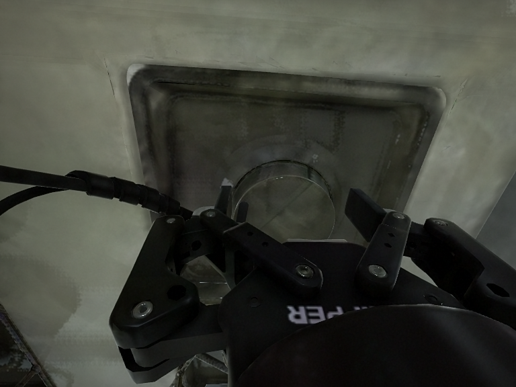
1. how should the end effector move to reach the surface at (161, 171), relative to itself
left 10.2cm, up 1.2cm, forward 1.8cm
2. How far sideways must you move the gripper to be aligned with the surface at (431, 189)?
right 12.6cm
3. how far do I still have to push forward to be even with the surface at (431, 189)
0.8cm
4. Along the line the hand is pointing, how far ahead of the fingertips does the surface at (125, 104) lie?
1.0cm
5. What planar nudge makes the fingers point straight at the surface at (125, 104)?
left 11.4cm, up 6.4cm
